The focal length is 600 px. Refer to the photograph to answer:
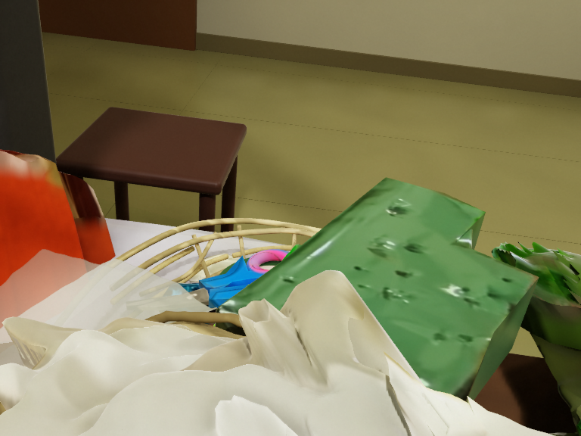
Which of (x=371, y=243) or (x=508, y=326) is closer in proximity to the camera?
(x=508, y=326)

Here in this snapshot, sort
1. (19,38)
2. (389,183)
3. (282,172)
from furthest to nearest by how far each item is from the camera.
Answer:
(282,172)
(19,38)
(389,183)

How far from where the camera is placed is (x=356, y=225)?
340 mm

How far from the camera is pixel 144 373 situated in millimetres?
182

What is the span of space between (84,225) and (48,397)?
0.296 m

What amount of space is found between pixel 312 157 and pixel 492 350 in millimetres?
1753

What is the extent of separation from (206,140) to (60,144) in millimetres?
867

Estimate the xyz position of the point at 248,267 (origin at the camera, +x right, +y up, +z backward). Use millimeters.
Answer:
(-29, -34, -421)

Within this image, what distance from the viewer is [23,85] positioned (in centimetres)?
64.2

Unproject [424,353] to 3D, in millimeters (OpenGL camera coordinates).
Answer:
(55, -56, -249)

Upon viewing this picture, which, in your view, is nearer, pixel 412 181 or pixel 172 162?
pixel 172 162

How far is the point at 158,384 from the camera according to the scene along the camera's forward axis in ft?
0.490

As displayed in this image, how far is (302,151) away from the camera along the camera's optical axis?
2056 mm

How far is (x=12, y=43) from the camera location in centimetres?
60.8

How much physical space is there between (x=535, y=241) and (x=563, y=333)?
1.451 metres

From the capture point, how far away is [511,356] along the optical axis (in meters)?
0.423

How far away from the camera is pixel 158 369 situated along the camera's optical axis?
184 mm
